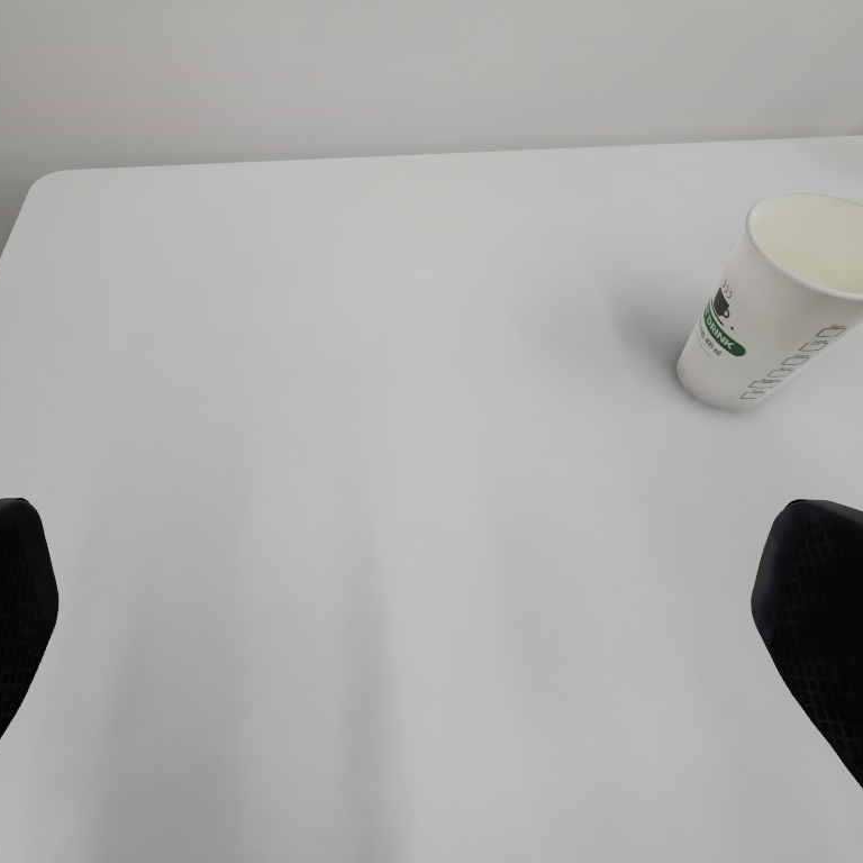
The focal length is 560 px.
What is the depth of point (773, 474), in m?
0.352
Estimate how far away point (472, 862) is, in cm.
24.8
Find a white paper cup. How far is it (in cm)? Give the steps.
Pixel: (756, 319)
Opposite edges: (742, 230), (828, 350)
Apparent size = √((828 − 742)² + (350 − 230)²) = 148 px
Physical size ≈ 8.2 cm
Depth = focal length × physical size / apparent size = 560 × 8.2 / 148 = 31.0 cm
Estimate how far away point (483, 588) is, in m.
0.315
